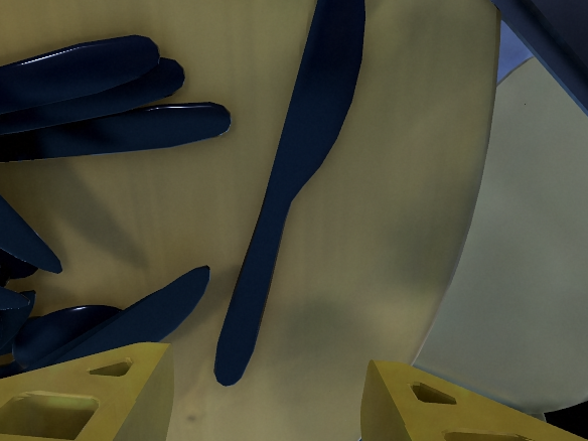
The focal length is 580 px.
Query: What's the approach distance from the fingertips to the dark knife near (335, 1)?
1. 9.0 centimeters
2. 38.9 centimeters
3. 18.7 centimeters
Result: 1. 9.0 centimeters
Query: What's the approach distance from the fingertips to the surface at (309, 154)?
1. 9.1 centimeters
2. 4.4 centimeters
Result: 1. 9.1 centimeters
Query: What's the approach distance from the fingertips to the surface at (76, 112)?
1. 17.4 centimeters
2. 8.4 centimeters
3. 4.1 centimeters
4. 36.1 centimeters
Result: 2. 8.4 centimeters
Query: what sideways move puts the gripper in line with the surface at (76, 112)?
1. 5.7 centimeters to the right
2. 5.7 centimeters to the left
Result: 2. 5.7 centimeters to the left
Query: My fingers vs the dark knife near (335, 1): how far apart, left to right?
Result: 1.4 centimeters to the right
